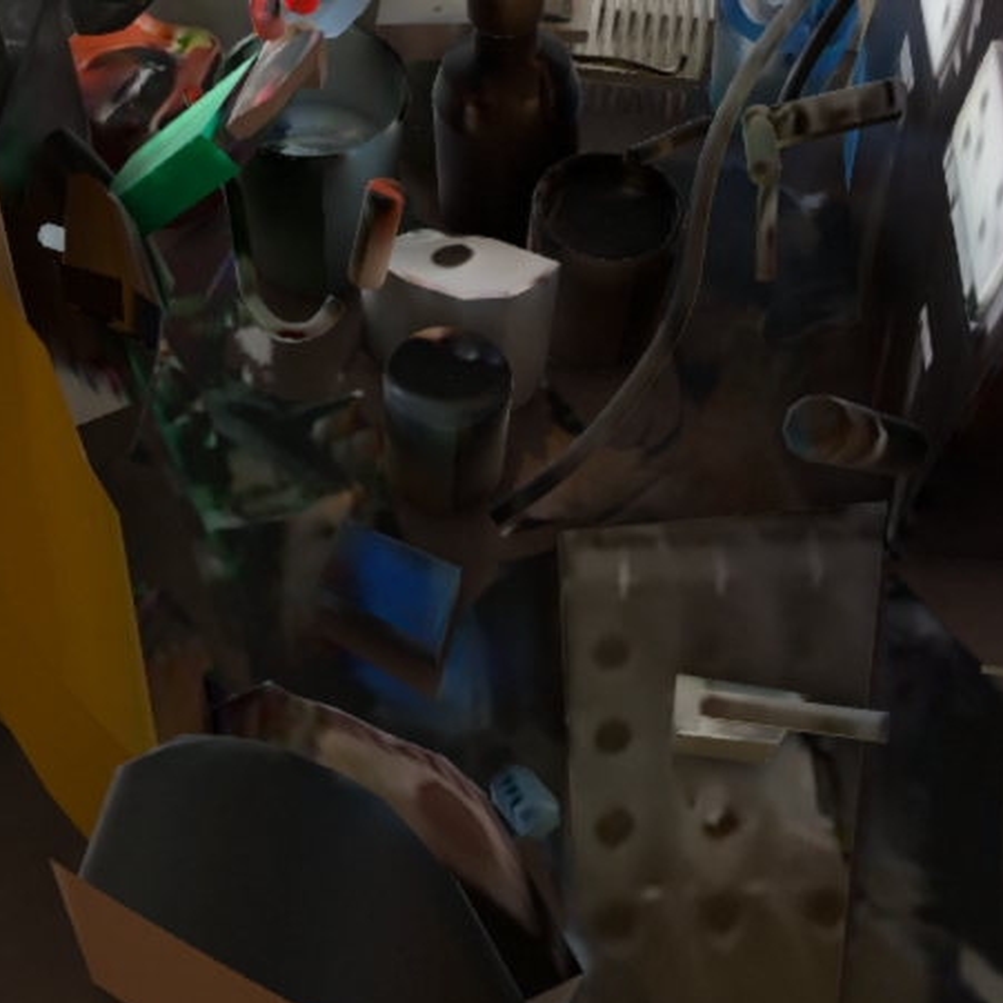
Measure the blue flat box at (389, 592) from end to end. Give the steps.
Actual size ≈ 5.4 cm
Edges: (323, 564), (448, 618)
Apparent size = sqrt((448 - 323)^2 + (618 - 564)^2) = 136 px
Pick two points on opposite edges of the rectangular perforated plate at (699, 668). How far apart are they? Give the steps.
Actual size ≈ 10.5 cm
Edges: (569, 787), (858, 784)
Apparent size = sqrt((858 - 569)^2 + (787 - 784)^2) = 289 px
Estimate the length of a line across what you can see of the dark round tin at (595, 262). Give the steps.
Actual size ≈ 9.4 cm
Edges: (567, 366), (625, 151)
Apparent size = sqrt((625 - 567)^2 + (366 - 151)^2) = 223 px
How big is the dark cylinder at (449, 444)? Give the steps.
Actual size ≈ 7.7 cm
Edges: (449, 327), (449, 513)
Apparent size = 513 - 327 = 186 px
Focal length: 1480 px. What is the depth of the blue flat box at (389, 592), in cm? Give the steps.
Distance from the camera = focal length * actual size / apparent size = 1480 * 5.4 / 136 = 58.8 cm
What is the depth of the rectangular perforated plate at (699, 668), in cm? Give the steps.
Distance from the camera = focal length * actual size / apparent size = 1480 * 10.5 / 289 = 53.8 cm
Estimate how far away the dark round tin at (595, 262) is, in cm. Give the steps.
Distance from the camera = focal length * actual size / apparent size = 1480 * 9.4 / 223 = 62.4 cm
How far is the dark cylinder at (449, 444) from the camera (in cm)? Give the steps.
Distance from the camera = focal length * actual size / apparent size = 1480 * 7.7 / 186 = 61.3 cm
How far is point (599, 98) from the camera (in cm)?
72.3
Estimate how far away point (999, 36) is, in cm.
50.7
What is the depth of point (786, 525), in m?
0.59
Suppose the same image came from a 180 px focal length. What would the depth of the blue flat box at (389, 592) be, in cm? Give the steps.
Distance from the camera = focal length * actual size / apparent size = 180 * 5.4 / 136 = 7.1 cm
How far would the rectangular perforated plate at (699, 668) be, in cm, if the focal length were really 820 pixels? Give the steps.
Distance from the camera = focal length * actual size / apparent size = 820 * 10.5 / 289 = 29.8 cm
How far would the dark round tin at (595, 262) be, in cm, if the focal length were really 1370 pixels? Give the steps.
Distance from the camera = focal length * actual size / apparent size = 1370 * 9.4 / 223 = 57.7 cm
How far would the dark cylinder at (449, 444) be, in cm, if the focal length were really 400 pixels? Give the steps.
Distance from the camera = focal length * actual size / apparent size = 400 * 7.7 / 186 = 16.6 cm
